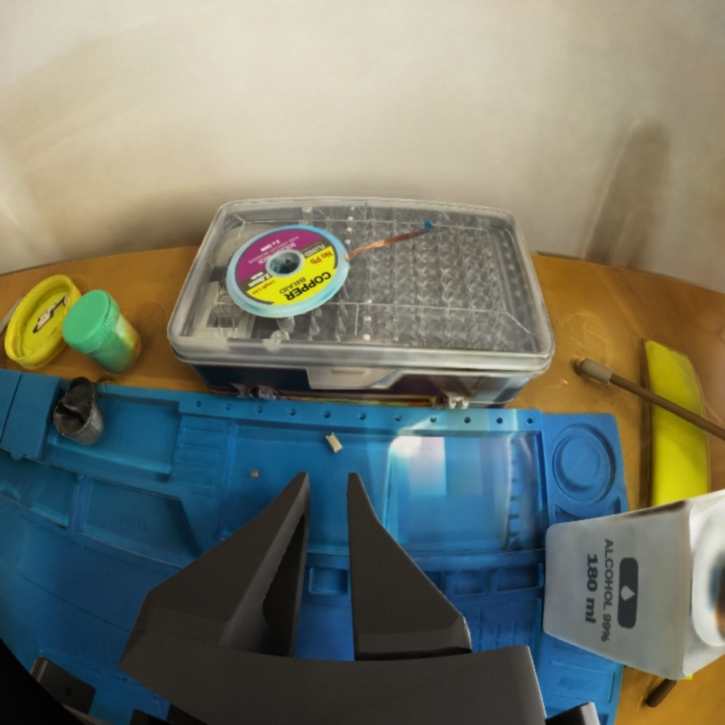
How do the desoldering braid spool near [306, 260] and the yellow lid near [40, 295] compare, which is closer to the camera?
the desoldering braid spool

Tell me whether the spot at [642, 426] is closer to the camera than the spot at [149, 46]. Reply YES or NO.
NO

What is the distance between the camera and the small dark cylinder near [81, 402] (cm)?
about 15.6 cm

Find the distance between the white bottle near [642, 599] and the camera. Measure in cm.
about 6.0 cm

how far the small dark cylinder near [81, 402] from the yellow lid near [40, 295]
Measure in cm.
about 13.0 cm

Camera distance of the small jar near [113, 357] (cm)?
about 16.1 cm

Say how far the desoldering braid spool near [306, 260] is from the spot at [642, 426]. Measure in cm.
about 19.6 cm

